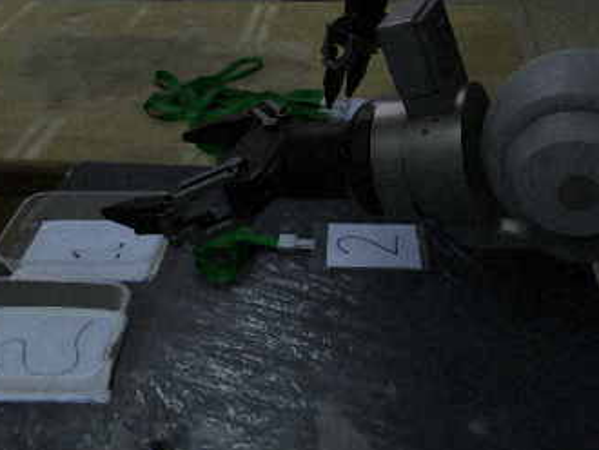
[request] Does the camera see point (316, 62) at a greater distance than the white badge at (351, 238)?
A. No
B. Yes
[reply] B. Yes
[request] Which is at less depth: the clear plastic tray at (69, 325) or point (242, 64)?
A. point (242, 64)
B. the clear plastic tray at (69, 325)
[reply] B. the clear plastic tray at (69, 325)
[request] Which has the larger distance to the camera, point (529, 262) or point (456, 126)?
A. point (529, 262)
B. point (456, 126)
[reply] A. point (529, 262)
